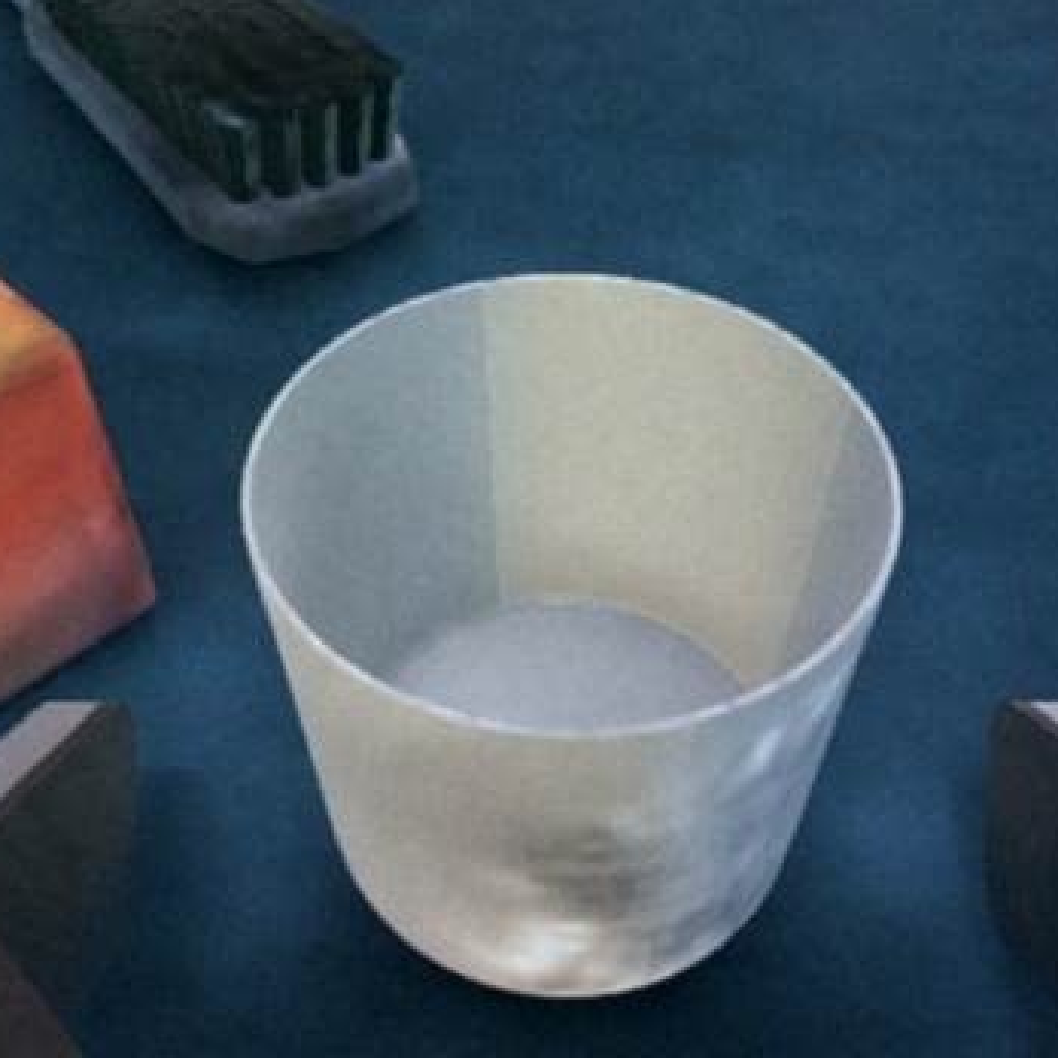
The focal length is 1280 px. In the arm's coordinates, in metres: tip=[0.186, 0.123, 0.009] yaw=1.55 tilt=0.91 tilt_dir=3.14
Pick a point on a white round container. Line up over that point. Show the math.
White round container: pixel (451, 521)
Where the gripper would land: (559, 849)
Error right in the image ≈ -0.011 m
Error up in the image ≈ 0.031 m
Image right, in the arm's axes = (cos(yaw), sin(yaw)) = (cos(1.55), sin(1.55)) = (0.021, 1.000)
Image up, in the arm's axes = (-sin(yaw), cos(yaw)) = (-1.000, 0.021)
Move = error right × image right + error up × image up = -0.011 × (0.021, 1.000) + 0.031 × (-1.000, 0.021) = (-0.031, -0.010) m
Target = tip + move = (0.186, 0.123) + (-0.031, -0.010) = (0.155, 0.113) m
Length of the move = √((-0.031)² + (-0.010)²) = 0.033 m
Lined up before moving (within 0.02 m)? 0.033 ≥ 0.02, so no
